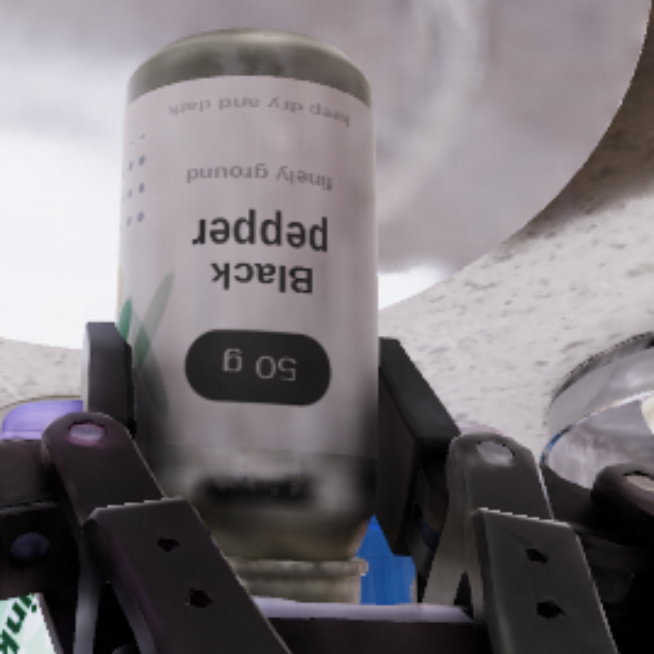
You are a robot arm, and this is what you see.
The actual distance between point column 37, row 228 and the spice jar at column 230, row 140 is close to 0.141 m.
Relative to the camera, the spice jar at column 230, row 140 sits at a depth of 0.153 m.
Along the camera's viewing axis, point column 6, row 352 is 0.354 m out.
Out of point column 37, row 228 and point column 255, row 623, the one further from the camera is point column 37, row 228.
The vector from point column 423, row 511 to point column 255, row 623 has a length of 0.057 m.
